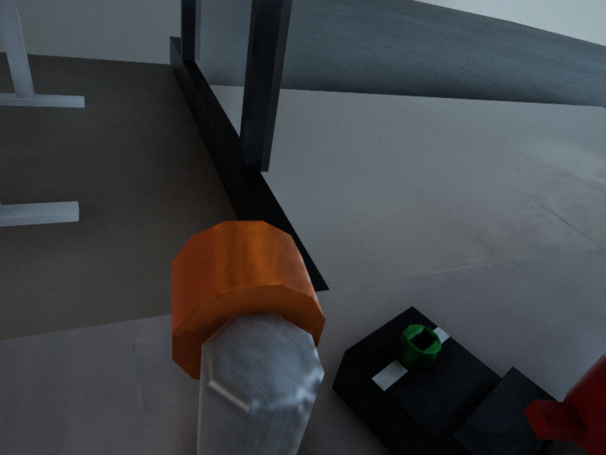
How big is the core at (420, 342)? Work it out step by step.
Physical span ≈ 1.8 cm
Edge pixels: (407, 370), (428, 327)
Apparent span = √((428 − 407)² + (370 − 327)²) = 48 px
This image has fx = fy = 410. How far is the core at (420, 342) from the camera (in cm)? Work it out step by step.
Depth = focal length × physical span / apparent span = 410 × 1.8 / 48 = 15.4 cm
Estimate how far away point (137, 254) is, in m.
1.277
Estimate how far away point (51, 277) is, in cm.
114.2
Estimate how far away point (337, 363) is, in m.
0.178
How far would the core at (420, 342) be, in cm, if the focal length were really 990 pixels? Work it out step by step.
Depth = focal length × physical span / apparent span = 990 × 1.8 / 48 = 37.1 cm
